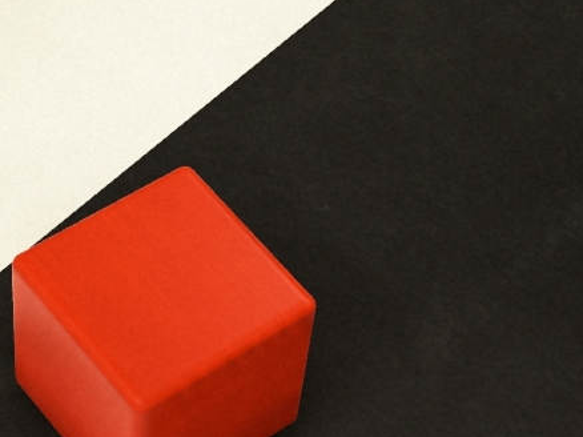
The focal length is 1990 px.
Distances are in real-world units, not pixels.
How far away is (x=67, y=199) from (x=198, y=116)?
0.144ft

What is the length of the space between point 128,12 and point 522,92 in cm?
11.2

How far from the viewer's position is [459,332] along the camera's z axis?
496 millimetres

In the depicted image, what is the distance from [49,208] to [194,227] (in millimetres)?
77

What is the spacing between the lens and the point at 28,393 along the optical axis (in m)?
0.469

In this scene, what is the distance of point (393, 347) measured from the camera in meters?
0.492

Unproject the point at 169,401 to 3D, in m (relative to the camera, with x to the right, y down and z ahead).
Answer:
(-0.026, 0.039, 0.422)

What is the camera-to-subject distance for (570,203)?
52.6 centimetres

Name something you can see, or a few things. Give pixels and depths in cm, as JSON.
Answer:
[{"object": "red cube", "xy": [217, 340], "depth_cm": 42.8}]

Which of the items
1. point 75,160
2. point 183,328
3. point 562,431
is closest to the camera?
point 183,328

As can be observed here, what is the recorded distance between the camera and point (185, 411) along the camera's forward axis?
16.92 inches

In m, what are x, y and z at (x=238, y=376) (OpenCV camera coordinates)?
(-0.011, 0.034, 0.435)

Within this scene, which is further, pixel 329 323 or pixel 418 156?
pixel 418 156

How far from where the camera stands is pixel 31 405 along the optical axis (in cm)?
47.2

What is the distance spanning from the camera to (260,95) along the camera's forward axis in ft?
1.769

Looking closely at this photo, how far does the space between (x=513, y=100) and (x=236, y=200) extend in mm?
86

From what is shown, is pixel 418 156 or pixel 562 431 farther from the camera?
pixel 418 156

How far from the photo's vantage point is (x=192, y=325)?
0.430 m
